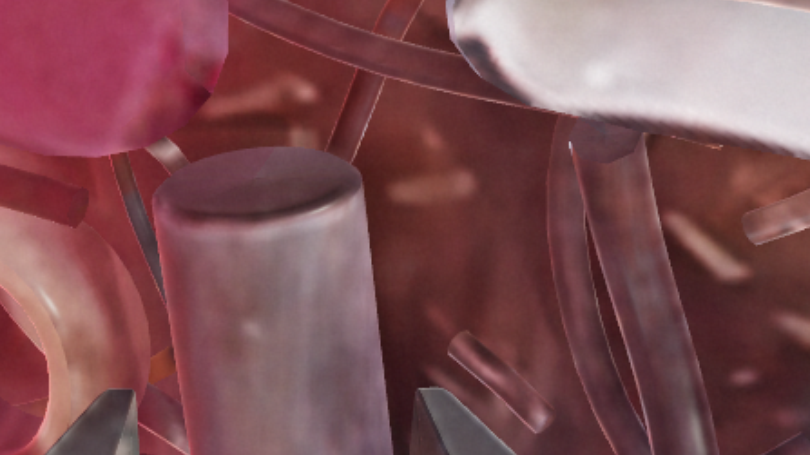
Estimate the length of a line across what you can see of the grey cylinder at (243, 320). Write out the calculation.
Physical size ≈ 2.2 cm
Opposite edges: (170, 329), (376, 306)
Size in pixels = √((376 − 170)² + (329 − 306)²) = 207 px
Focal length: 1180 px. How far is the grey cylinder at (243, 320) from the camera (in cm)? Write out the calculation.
Depth = focal length × physical size ÷ size in pixels = 1180 × 2.2 ÷ 207 = 12.5 cm
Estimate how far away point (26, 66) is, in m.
0.122
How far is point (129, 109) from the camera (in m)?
0.119
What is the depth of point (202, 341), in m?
0.121
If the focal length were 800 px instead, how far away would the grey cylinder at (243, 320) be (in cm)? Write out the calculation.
Depth = focal length × physical size ÷ size in pixels = 800 × 2.2 ÷ 207 = 8.5 cm
